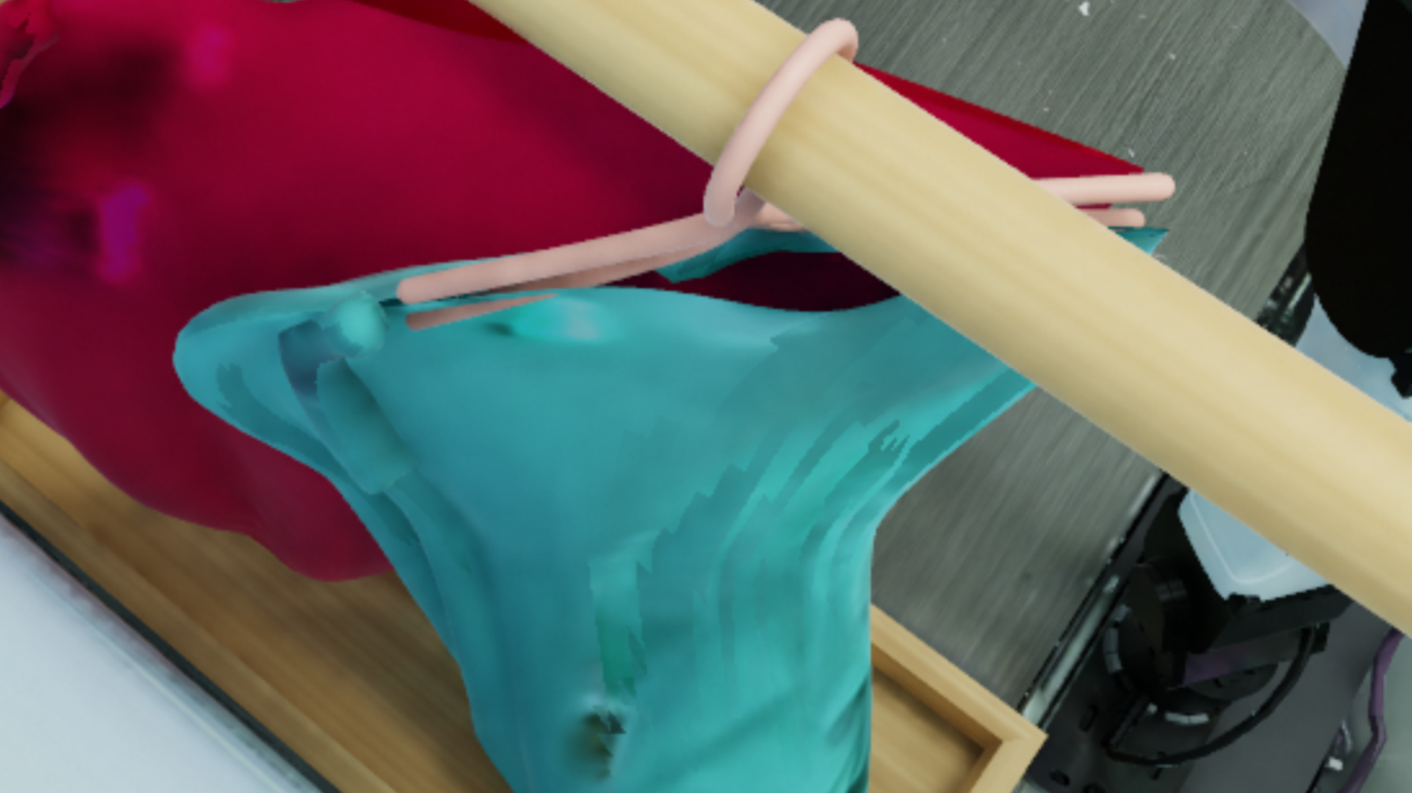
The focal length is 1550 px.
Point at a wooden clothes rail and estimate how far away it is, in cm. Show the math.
Position in the image: (964, 209)
Edge pixels: (1074, 409), (1169, 269)
Span in pixels = sqrt((1169 - 1074)^2 + (409 - 269)^2) = 169 px
Real span: about 3.0 cm
Depth = focal length * real span / span in pixels = 1550 * 3.0 / 169 = 27.5 cm
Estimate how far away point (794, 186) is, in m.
0.290
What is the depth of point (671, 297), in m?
0.387
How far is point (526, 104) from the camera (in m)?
0.432
